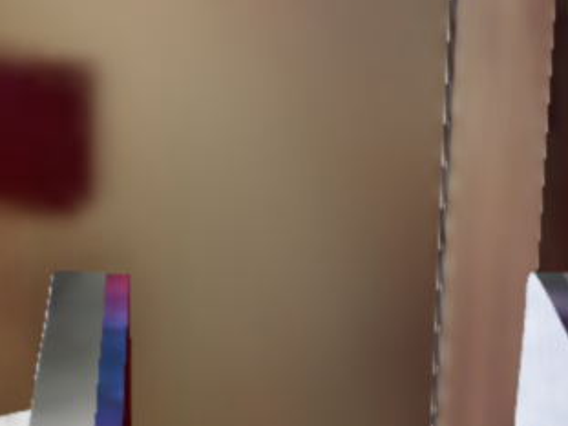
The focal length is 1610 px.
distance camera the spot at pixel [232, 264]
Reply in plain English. The spot at pixel [232, 264] has a depth from the camera of 18 centimetres.
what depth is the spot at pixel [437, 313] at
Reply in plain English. In this image, the depth of the spot at pixel [437, 313] is roughly 21 centimetres.
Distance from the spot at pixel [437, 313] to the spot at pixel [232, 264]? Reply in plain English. Straight-line distance, the spot at pixel [232, 264] to the spot at pixel [437, 313]: 4 centimetres.
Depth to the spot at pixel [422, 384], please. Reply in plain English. The camera is separated from the spot at pixel [422, 384] by 21 centimetres.
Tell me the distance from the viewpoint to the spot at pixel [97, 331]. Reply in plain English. Looking through the camera, the spot at pixel [97, 331] is about 13 centimetres away.
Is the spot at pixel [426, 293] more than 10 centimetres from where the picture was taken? yes
